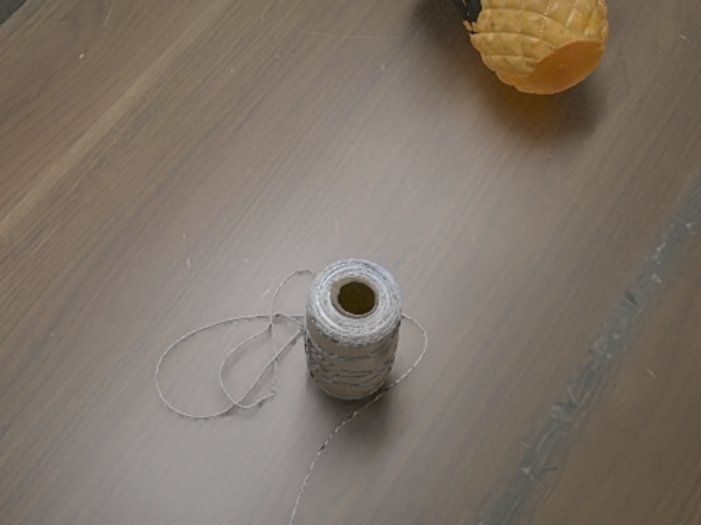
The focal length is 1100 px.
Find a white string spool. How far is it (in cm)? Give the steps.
Pixel: (353, 325)
Edges: (303, 322), (399, 335)
Apparent span = √((399 - 303)² + (335 - 322)²) = 97 px
True span ≈ 5.3 cm
Distance = focal length · true span / apparent span = 1100 · 5.3 / 97 = 60.1 cm
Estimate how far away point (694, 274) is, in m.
0.695
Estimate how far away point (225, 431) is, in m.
0.646
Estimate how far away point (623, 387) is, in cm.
66.1
